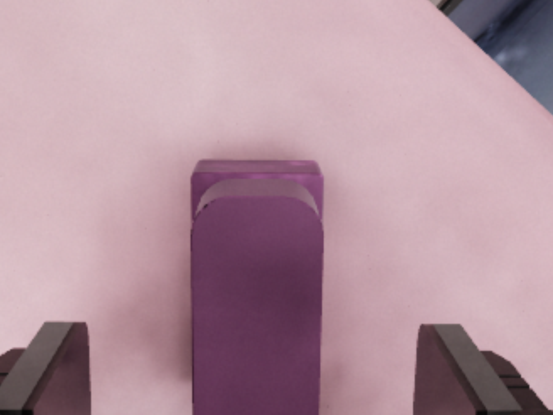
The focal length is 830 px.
> Tell me the distance from the viewpoint to the purple block @ <272, 314>.
7.1 in.
> For this image, is the point at <145, 9> less than 20 in away from the camera? (yes/no)
Yes.
> Find the depth of the point at <225, 179>.
7.6 in.
> What is the distance between the camera and the point at <118, 280>?
8.6 in.
